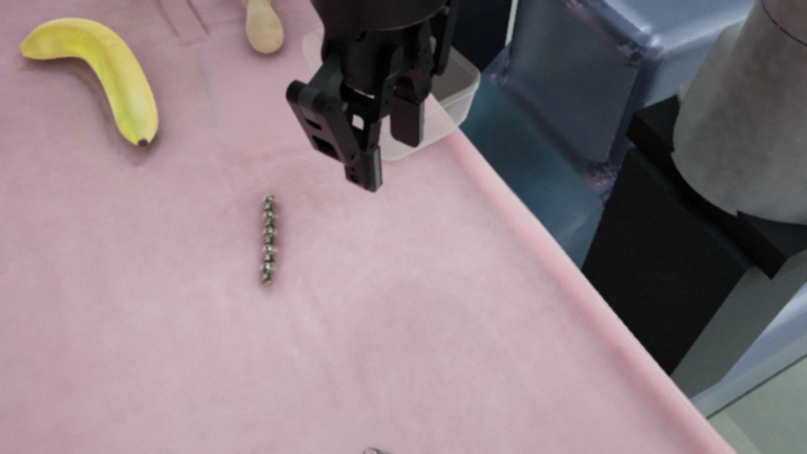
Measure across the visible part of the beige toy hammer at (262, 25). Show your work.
Physical size ≈ 3.3 cm
Edges: (246, 28), (280, 23)
Size in the image = √((280 - 246)² + (28 - 23)²) = 34 px
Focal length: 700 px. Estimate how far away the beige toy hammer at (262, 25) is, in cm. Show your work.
Depth = focal length × physical size / size in the image = 700 × 3.3 / 34 = 67.9 cm
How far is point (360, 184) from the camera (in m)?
0.427
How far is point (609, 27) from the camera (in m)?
0.674
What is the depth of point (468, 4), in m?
0.891
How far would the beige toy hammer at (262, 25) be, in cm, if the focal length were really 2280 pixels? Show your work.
Depth = focal length × physical size / size in the image = 2280 × 3.3 / 34 = 221.3 cm
